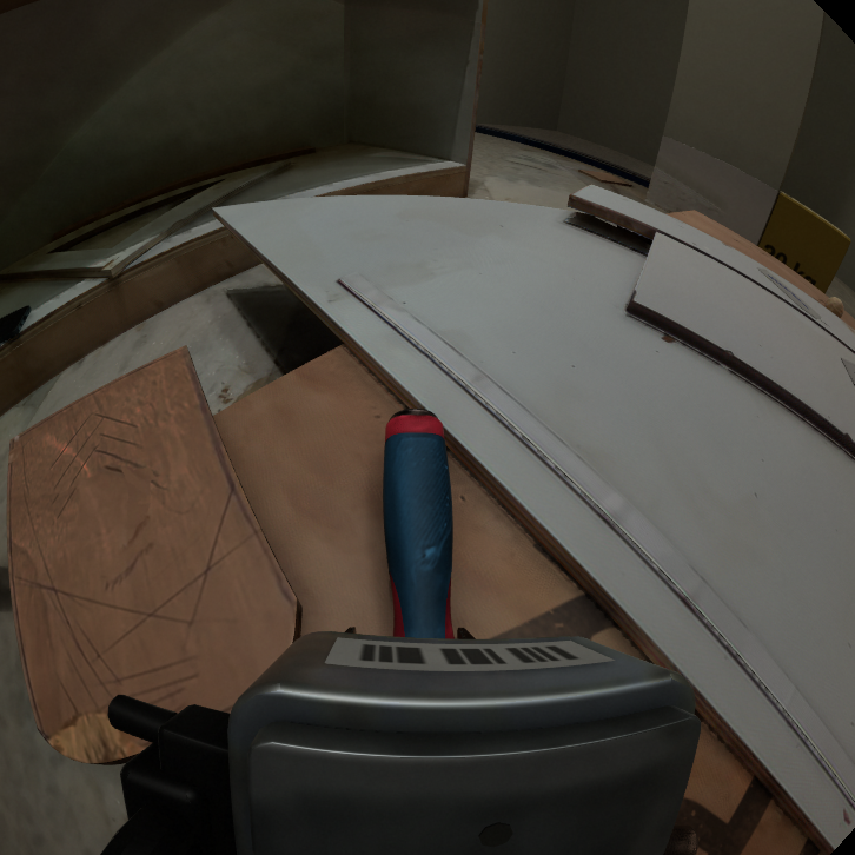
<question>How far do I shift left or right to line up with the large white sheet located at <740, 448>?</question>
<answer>Right 0.253 m</answer>
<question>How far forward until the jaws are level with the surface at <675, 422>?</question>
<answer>0.091 m</answer>
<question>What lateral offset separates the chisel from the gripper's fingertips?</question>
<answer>Right 0.009 m</answer>
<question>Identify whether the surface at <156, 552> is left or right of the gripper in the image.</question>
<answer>Left</answer>
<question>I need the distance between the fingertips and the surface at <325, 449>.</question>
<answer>0.120 m</answer>
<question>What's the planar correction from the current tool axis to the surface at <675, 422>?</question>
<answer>Right 0.195 m, up 0.090 m</answer>
